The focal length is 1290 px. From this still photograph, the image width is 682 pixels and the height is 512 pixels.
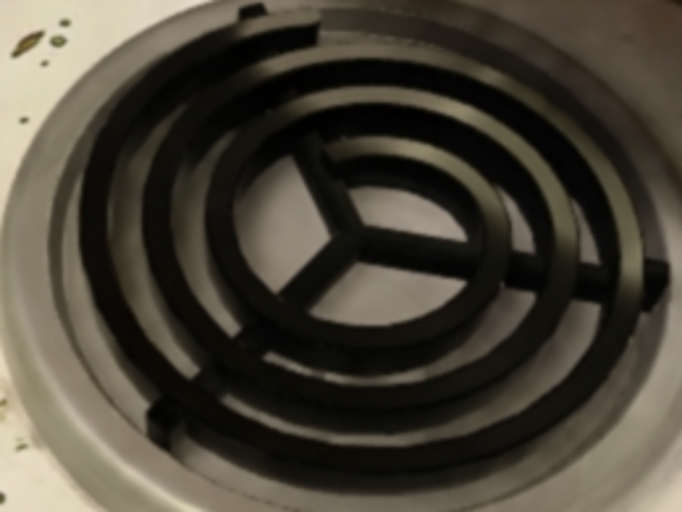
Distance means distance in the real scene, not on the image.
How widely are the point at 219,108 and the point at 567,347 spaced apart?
79mm

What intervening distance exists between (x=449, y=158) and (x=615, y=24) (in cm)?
6.9

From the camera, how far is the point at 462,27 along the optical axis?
275mm

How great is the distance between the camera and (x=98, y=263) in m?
0.227

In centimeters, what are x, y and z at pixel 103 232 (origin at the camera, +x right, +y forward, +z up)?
(-4.3, 23.1, 0.4)

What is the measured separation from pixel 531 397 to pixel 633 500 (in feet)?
0.081

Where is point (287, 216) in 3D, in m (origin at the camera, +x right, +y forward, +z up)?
(-0.011, 0.252, 0.008)

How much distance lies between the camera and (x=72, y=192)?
0.817 ft

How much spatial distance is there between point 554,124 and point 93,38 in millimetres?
99

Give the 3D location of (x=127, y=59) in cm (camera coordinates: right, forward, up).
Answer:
(-4.3, 26.2, 4.0)

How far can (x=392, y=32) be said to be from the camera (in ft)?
0.915

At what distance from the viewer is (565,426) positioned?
8.92 inches

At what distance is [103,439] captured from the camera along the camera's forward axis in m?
0.215

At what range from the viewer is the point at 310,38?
0.266 metres

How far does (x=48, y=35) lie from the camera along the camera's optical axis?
278mm

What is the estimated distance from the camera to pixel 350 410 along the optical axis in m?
0.218
